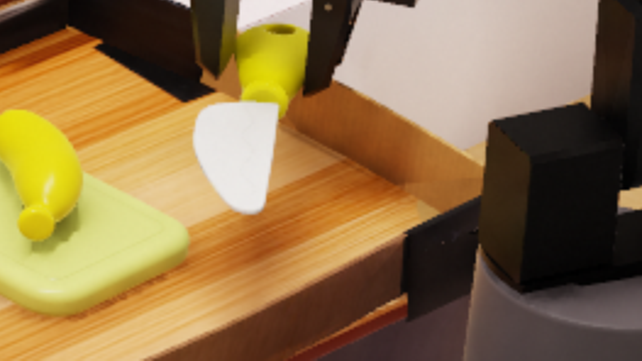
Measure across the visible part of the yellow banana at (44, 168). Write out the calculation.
True span ≈ 2.4 cm
Opposite edges: (12, 179), (77, 158)
Span in pixels = √((77 - 12)² + (179 - 158)²) = 68 px
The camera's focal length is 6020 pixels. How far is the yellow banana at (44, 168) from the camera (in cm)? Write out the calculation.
Depth = focal length × true span / span in pixels = 6020 × 2.4 / 68 = 212.5 cm
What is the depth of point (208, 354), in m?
2.020
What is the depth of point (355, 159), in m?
2.186
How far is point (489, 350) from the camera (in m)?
1.922
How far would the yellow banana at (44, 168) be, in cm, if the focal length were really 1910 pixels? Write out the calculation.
Depth = focal length × true span / span in pixels = 1910 × 2.4 / 68 = 67.4 cm
